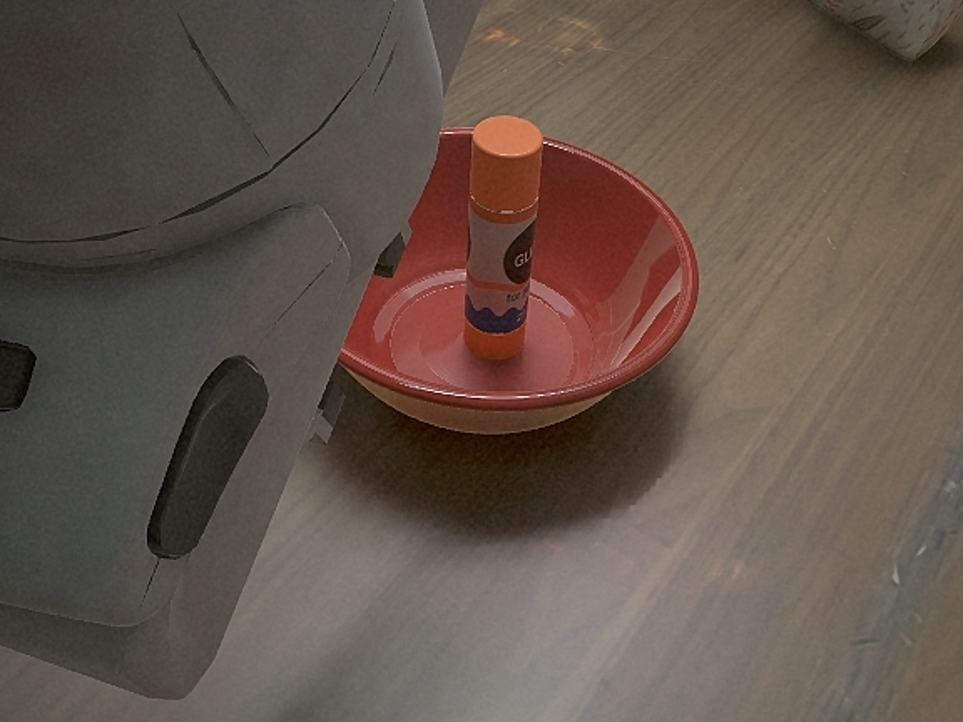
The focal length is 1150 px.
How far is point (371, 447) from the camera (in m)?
0.43
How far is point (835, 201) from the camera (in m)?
0.59
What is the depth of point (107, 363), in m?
0.16
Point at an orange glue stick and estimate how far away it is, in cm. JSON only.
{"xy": [485, 301], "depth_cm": 45.0}
